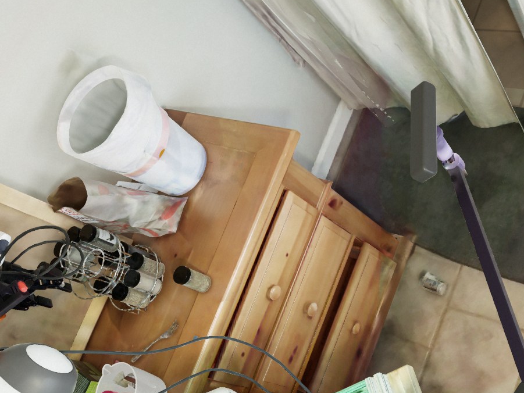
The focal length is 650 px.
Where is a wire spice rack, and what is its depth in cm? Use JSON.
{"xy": [120, 261], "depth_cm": 154.4}
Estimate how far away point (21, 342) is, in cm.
161.6
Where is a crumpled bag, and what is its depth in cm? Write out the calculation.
Pixel: (113, 206)
Edge pixels: (48, 196), (179, 220)
Size in pixels = √((179 - 48)² + (220 - 196)²) = 133 px
True size ≈ 32.4 cm
Distance from the camera = focal length · true size / size in pixels = 650 · 32.4 / 133 = 158.3 cm
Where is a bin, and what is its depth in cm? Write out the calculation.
Pixel: (128, 124)
Edge pixels: (66, 99), (206, 155)
Size in pixels = √((206 - 66)² + (155 - 99)²) = 151 px
True size ≈ 36.8 cm
Distance from the camera = focal length · true size / size in pixels = 650 · 36.8 / 151 = 158.4 cm
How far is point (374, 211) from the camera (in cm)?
250.9
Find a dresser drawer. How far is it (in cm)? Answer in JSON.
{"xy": [323, 249], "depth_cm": 194.9}
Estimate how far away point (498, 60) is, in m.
2.464
